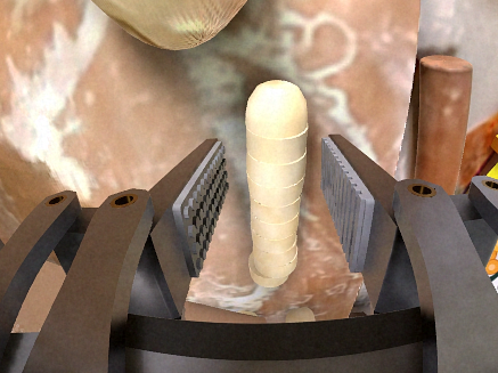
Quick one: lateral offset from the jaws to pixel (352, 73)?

3.4 centimetres to the right

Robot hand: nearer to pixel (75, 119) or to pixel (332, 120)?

pixel (332, 120)

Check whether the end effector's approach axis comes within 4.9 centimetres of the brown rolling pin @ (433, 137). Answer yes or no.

no

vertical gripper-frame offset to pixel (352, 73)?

3.7 centimetres up

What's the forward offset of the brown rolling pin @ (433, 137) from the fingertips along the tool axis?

2.2 centimetres

